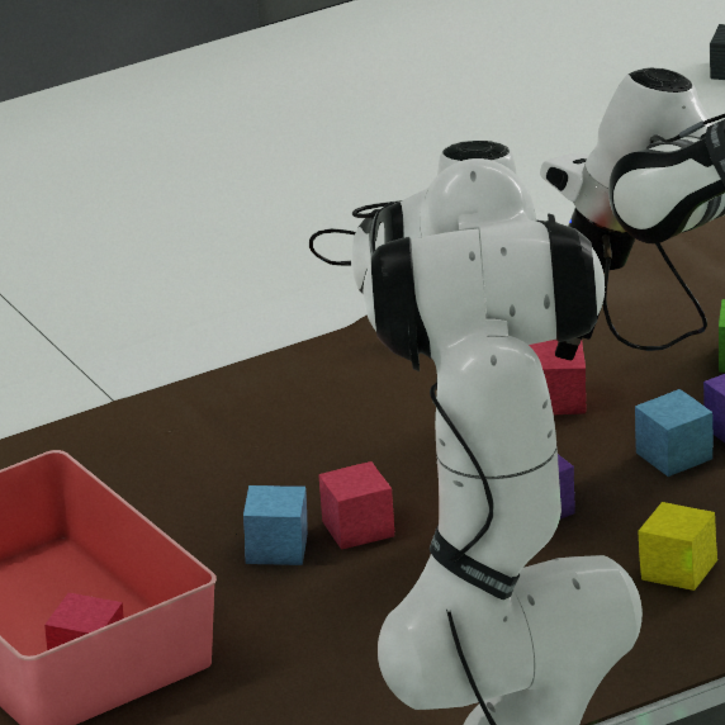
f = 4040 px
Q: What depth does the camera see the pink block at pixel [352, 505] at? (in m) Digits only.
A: 4.33
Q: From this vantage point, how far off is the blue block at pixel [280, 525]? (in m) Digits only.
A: 4.31
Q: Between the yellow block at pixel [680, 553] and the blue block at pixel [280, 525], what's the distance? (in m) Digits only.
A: 0.43
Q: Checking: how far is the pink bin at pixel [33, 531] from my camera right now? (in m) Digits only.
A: 4.37
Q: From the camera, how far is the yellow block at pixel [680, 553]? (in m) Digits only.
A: 4.24
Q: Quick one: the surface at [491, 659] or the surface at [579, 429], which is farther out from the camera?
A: surface at [579, 429]
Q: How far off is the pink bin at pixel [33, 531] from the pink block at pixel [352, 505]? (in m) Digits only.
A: 0.35
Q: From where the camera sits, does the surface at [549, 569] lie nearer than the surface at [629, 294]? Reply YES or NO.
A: YES
